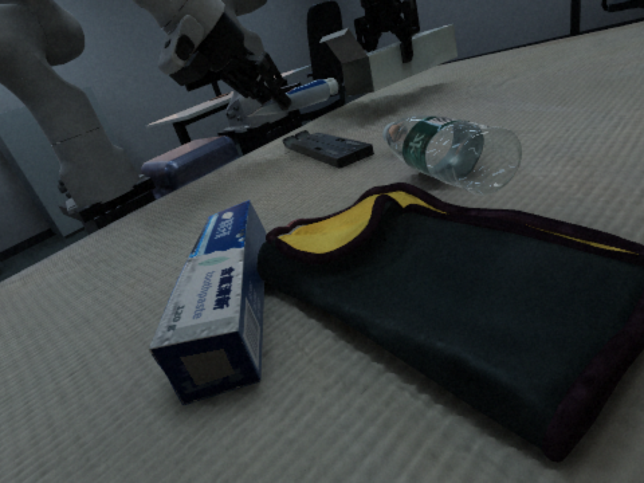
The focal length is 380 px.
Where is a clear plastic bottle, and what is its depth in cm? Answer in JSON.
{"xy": [466, 158], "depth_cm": 33.1}
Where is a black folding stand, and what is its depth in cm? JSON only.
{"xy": [325, 153], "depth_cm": 59.9}
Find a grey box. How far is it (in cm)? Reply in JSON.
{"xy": [373, 67], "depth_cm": 70.8}
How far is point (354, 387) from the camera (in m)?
0.213
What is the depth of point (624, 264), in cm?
20.5
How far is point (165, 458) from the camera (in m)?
0.212
